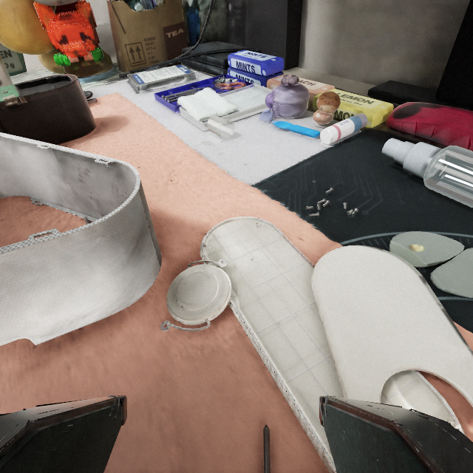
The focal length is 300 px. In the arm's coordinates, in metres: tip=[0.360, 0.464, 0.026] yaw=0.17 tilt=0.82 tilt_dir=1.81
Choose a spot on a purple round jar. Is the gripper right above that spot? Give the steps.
Purple round jar: at (281, 98)
Going straight down, the gripper lands at: (241, 467)
Gap right in the image ~ 0.051 m
Gap up in the image ~ 0.324 m
Image right, in the arm's axes = (cos(yaw), sin(yaw)) = (cos(0.17), sin(0.17)) = (0.986, 0.169)
Image up, in the arm's axes = (-sin(yaw), cos(yaw)) = (-0.169, 0.986)
Move = gap right * image right + gap up * image up = 0.051 * (0.986, 0.169) + 0.324 * (-0.169, 0.986) = (-0.004, 0.328) m
New position = tip + move = (0.360, 0.464) + (-0.004, 0.328) = (0.356, 0.792) m
Distance to move = sqrt((-0.004)**2 + 0.328**2) = 0.328 m
Lined up (within 0.02 m)? 0.328 >= 0.02, so no
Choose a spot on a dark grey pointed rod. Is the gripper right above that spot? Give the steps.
Dark grey pointed rod: at (265, 455)
Going straight down, the gripper lands at: (241, 467)
Gap right in the image ~ 0.010 m
Gap up in the image ~ 0.002 m
Image right, in the arm's axes = (cos(yaw), sin(yaw)) = (cos(0.17), sin(0.17)) = (0.986, 0.169)
Image up, in the arm's axes = (-sin(yaw), cos(yaw)) = (-0.169, 0.986)
Move = gap right * image right + gap up * image up = 0.010 * (0.986, 0.169) + 0.002 * (-0.169, 0.986) = (0.010, 0.004) m
New position = tip + move = (0.360, 0.464) + (0.010, 0.004) = (0.370, 0.468) m
Distance to move = sqrt(0.010**2 + 0.004**2) = 0.011 m
Lined up (within 0.02 m)? 0.011 < 0.02, so yes
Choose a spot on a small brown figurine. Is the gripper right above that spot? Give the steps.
Small brown figurine: at (320, 117)
Going straight down, the gripper lands at: (241, 467)
Gap right in the image ~ 0.088 m
Gap up in the image ~ 0.291 m
Image right, in the arm's axes = (cos(yaw), sin(yaw)) = (cos(0.17), sin(0.17)) = (0.986, 0.169)
Image up, in the arm's axes = (-sin(yaw), cos(yaw)) = (-0.169, 0.986)
Move = gap right * image right + gap up * image up = 0.088 * (0.986, 0.169) + 0.291 * (-0.169, 0.986) = (0.038, 0.302) m
New position = tip + move = (0.360, 0.464) + (0.038, 0.302) = (0.398, 0.766) m
Distance to move = sqrt(0.038**2 + 0.302**2) = 0.304 m
Lined up (within 0.02 m)? 0.304 >= 0.02, so no
